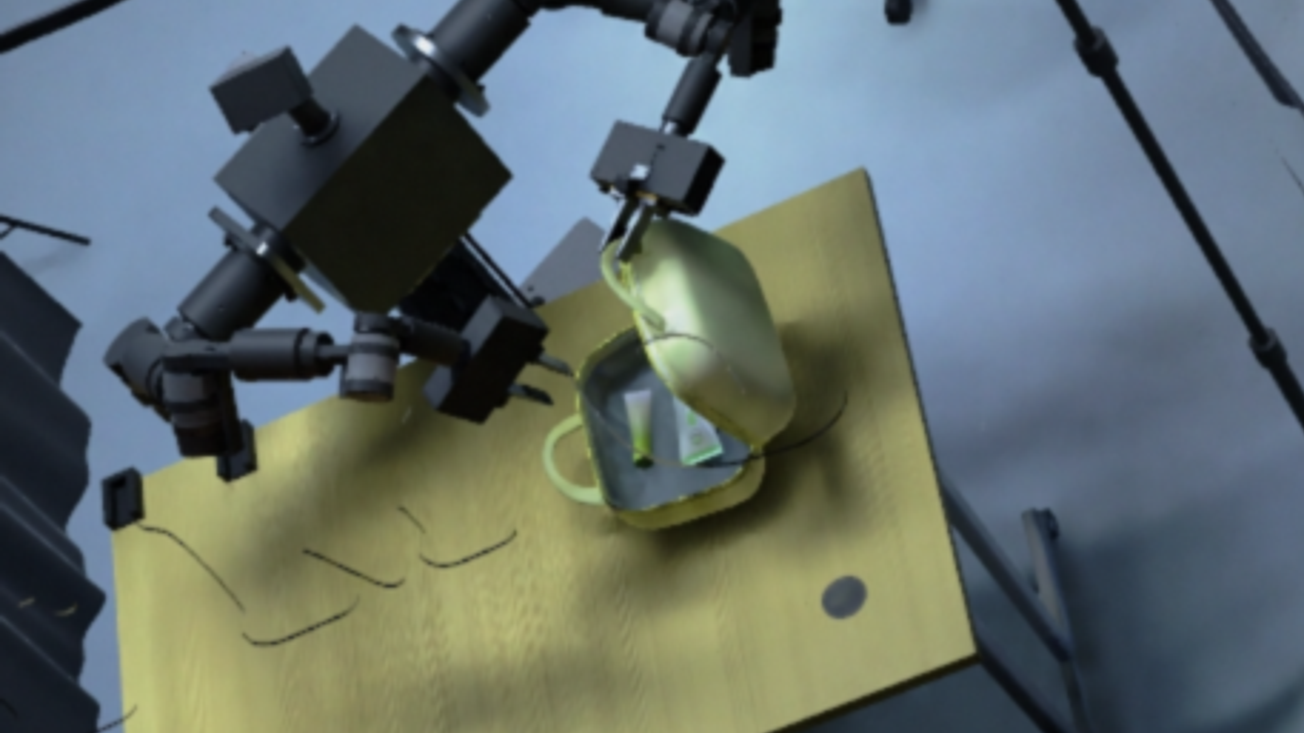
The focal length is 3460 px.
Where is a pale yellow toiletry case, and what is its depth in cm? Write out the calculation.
Position in the image: (686, 289)
Edge pixels: (639, 527), (726, 240)
Size in the image = sqrt((726 - 639)^2 + (527 - 240)^2) = 300 px
Real size: about 39.0 cm
Depth = focal length * real size / size in the image = 3460 * 39.0 / 300 = 449.8 cm
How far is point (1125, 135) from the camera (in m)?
5.530
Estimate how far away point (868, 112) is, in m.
5.789
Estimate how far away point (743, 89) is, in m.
5.937
